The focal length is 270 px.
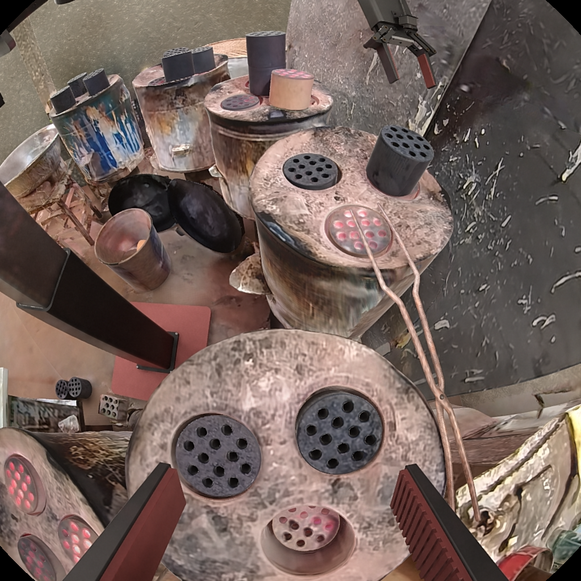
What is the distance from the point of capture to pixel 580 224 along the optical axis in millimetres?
227

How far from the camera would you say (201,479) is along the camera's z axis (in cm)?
23.7

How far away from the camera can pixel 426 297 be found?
0.685 metres

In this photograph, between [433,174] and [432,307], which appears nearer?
[433,174]

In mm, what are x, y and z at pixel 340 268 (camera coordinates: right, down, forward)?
(67, -29, 353)

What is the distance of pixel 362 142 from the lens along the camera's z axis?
485 millimetres

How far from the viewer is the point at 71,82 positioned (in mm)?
610

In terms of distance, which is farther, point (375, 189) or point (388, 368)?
point (375, 189)

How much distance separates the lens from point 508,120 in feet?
0.974

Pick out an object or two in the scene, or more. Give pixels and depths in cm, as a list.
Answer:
- bucket [126,225]: 113.4 cm
- blue drum stove [108,128]: 78.5 cm
- black pan [213,213]: 115.5 cm
- black briquette [401,143]: 36.4 cm

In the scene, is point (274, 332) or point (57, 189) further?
point (57, 189)

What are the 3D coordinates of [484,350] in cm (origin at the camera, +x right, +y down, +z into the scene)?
(44.8, 14.0, 49.2)

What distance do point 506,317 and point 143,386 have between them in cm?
131.9

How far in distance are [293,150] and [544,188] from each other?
1.578 ft

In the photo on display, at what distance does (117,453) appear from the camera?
361 mm

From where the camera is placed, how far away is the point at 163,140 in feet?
2.676

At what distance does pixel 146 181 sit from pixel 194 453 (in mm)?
1251

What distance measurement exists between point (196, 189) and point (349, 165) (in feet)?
2.584
